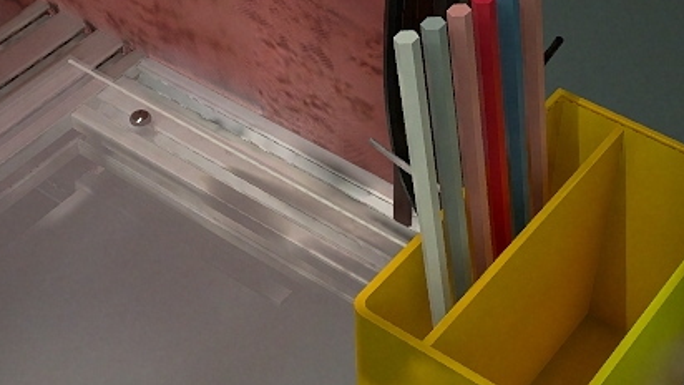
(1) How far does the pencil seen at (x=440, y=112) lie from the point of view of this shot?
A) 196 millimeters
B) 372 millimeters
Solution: B
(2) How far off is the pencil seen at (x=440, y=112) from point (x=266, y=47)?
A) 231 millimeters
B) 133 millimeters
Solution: A
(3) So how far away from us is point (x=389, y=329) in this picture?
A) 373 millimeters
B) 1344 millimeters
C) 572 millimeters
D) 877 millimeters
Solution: A
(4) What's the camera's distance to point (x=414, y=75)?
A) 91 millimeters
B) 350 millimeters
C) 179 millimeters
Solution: B
